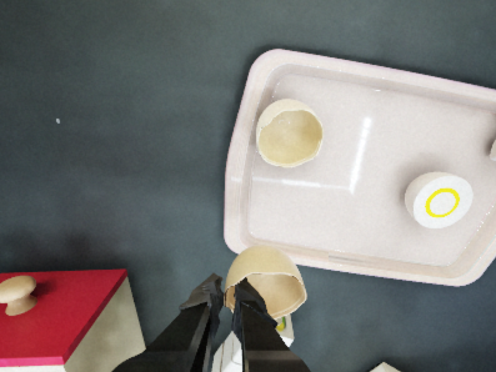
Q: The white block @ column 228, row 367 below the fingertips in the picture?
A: yes
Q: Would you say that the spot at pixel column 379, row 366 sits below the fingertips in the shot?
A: yes
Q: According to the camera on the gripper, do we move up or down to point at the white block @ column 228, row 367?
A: down
